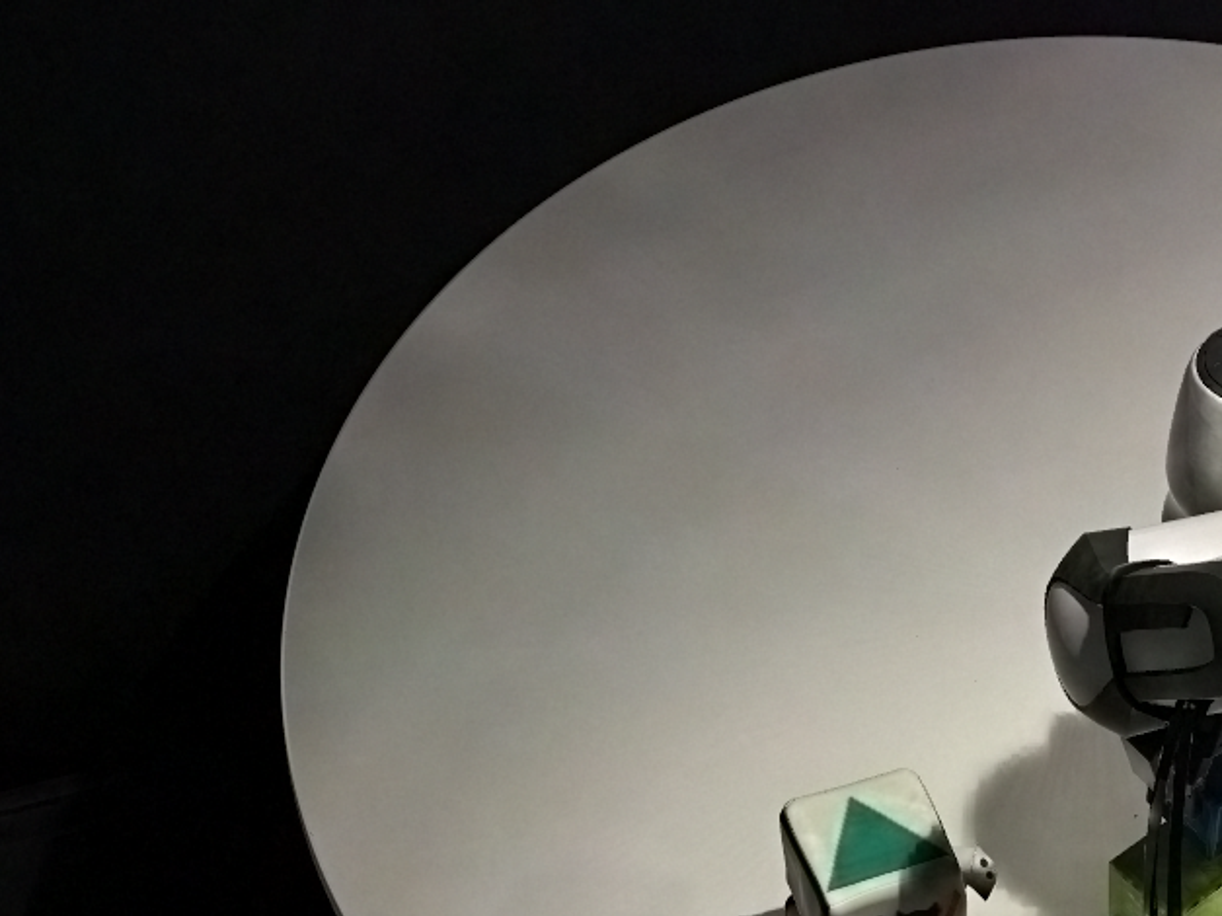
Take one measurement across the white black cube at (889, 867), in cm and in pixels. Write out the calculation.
Real size ≈ 10.4 cm
Endpoints: (793, 895), (962, 847)
Size in pixels = √((962 − 793)² + (895 − 847)²) = 176 px
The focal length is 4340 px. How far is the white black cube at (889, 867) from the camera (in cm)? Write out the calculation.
Depth = focal length × real size / size in pixels = 4340 × 10.4 / 176 = 256.5 cm
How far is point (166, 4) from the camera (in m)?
2.87
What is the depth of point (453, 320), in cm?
280.6
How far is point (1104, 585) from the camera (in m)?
2.04
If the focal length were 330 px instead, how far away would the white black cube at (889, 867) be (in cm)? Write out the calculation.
Depth = focal length × real size / size in pixels = 330 × 10.4 / 176 = 19.5 cm
